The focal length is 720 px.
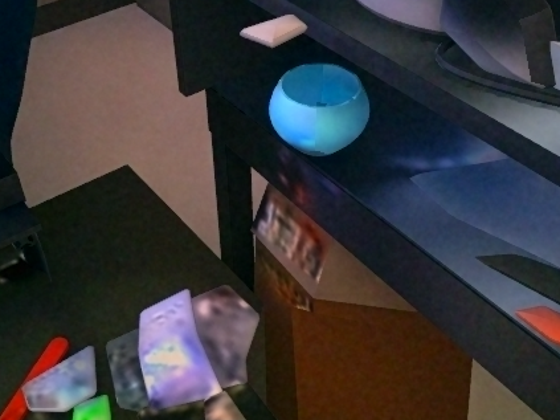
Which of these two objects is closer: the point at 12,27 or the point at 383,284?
the point at 12,27

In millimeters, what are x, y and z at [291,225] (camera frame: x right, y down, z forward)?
(15, 20, 926)

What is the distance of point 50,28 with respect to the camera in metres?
2.551

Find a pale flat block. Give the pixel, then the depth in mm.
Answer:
[269, 37], 563 mm

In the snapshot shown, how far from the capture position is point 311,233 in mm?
904

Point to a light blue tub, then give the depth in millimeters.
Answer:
(332, 121), 754 millimeters

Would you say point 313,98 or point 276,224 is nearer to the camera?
point 313,98

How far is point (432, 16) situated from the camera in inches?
21.94

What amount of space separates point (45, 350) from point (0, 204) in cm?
27.2

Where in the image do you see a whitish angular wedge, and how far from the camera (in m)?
(82, 386), 0.848 m

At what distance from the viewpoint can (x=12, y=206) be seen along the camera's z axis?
71.6 centimetres

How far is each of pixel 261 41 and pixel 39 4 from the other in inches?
85.38

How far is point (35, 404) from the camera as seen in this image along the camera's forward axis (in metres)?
0.828

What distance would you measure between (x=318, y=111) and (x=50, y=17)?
80.92 inches

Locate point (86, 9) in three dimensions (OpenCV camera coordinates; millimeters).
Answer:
(-703, -728, 2601)

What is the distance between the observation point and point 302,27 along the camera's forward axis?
577 mm

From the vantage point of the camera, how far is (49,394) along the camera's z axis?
0.837m

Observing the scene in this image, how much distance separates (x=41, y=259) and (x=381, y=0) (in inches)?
24.65

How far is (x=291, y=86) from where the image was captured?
2.734 ft

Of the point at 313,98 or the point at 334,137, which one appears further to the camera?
the point at 313,98
